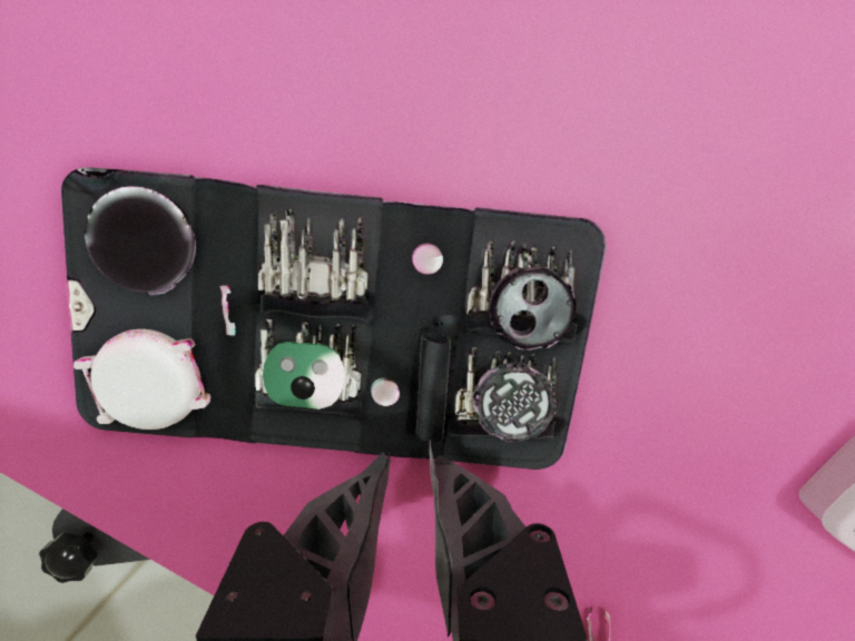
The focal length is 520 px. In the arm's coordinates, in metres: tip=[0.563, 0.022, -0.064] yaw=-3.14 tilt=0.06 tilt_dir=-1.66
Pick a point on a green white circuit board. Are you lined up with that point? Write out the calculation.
Green white circuit board: pixel (294, 370)
Where the gripper would land: (411, 415)
Gap right in the image ≈ -0.046 m
Gap up in the image ≈ 0.024 m
Image right, in the arm's axes = (cos(yaw), sin(yaw)) = (cos(-3.14), sin(-3.14)) = (-1.000, -0.002)
Image up, in the arm's axes = (-sin(yaw), cos(yaw)) = (0.002, -1.000)
Move = gap right × image right + gap up × image up = -0.046 × (-1.000, -0.002) + 0.024 × (0.002, -1.000) = (0.046, -0.024) m
Target = tip + move = (0.563, 0.022) + (0.046, -0.024) = (0.609, -0.002) m
Distance to move = √(0.046² + (-0.024)²) = 0.052 m
Lined up (within 0.02 m)? 0.052 ≥ 0.02, so no
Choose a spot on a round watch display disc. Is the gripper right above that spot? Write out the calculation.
Round watch display disc: pixel (498, 406)
Where the gripper would land: (411, 415)
Gap right in the image ≈ 0.035 m
Gap up in the image ≈ 0.008 m
Image right, in the arm's axes = (cos(yaw), sin(yaw)) = (cos(-3.14), sin(-3.14)) = (-1.000, -0.002)
Image up, in the arm's axes = (-sin(yaw), cos(yaw)) = (0.002, -1.000)
Move = gap right × image right + gap up × image up = 0.035 × (-1.000, -0.002) + 0.008 × (0.002, -1.000) = (-0.035, -0.008) m
Target = tip + move = (0.563, 0.022) + (-0.035, -0.008) = (0.528, 0.014) m
Distance to move = √((-0.035)² + (-0.008)²) = 0.036 m
Lined up (within 0.02 m)? 0.036 ≥ 0.02, so no
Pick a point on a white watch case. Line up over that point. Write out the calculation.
White watch case: pixel (134, 391)
Where the gripper would land: (411, 415)
Gap right in the image ≈ -0.109 m
Gap up in the image ≈ 0.015 m
Image right, in the arm's axes = (cos(yaw), sin(yaw)) = (cos(-3.14), sin(-3.14)) = (-1.000, -0.002)
Image up, in the arm's axes = (-sin(yaw), cos(yaw)) = (0.002, -1.000)
Move = gap right × image right + gap up × image up = -0.109 × (-1.000, -0.002) + 0.015 × (0.002, -1.000) = (0.109, -0.015) m
Target = tip + move = (0.563, 0.022) + (0.109, -0.015) = (0.672, 0.007) m
Distance to move = √(0.109² + (-0.015)²) = 0.110 m
Lined up to begin with (within 0.02 m)? 0.110 ≥ 0.02, so no
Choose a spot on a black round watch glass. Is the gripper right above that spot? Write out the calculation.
Black round watch glass: pixel (127, 233)
Where the gripper would land: (411, 415)
Gap right in the image ≈ -0.106 m
Gap up in the image ≈ 0.077 m
Image right, in the arm's axes = (cos(yaw), sin(yaw)) = (cos(-3.14), sin(-3.14)) = (-1.000, -0.002)
Image up, in the arm's axes = (-sin(yaw), cos(yaw)) = (0.002, -1.000)
Move = gap right × image right + gap up × image up = -0.106 × (-1.000, -0.002) + 0.077 × (0.002, -1.000) = (0.106, -0.077) m
Target = tip + move = (0.563, 0.022) + (0.106, -0.077) = (0.669, -0.055) m
Distance to move = √(0.106² + (-0.077)²) = 0.131 m
Lined up (within 0.02 m)? 0.131 ≥ 0.02, so no
